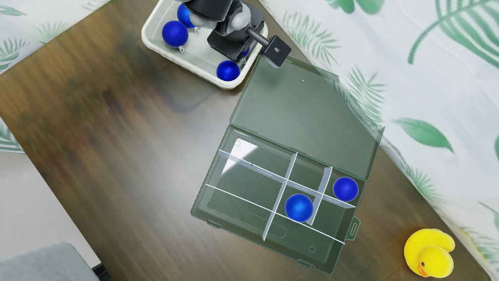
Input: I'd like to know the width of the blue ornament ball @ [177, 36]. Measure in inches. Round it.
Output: 2 inches
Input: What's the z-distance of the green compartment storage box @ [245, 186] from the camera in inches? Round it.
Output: 26 inches
